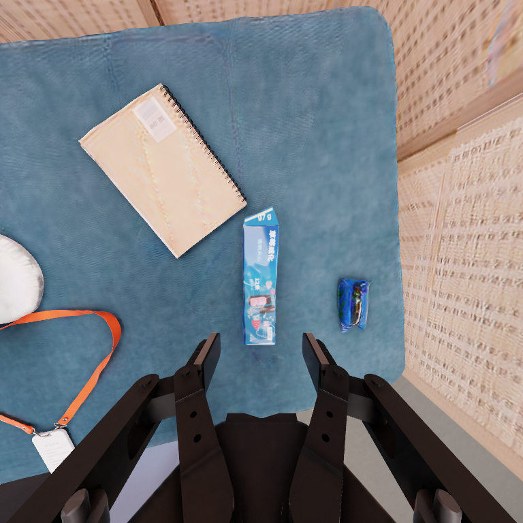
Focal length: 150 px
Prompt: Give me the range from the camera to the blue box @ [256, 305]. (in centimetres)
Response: 24.9 cm

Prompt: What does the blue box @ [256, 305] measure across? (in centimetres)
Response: 5.3 cm

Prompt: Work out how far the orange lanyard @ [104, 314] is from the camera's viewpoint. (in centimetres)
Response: 26.1 cm

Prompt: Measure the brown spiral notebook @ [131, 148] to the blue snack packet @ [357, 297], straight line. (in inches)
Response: 17.2 in

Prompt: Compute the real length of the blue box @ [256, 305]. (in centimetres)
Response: 22.1 cm

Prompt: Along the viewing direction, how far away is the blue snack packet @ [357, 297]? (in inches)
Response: 10.8 in

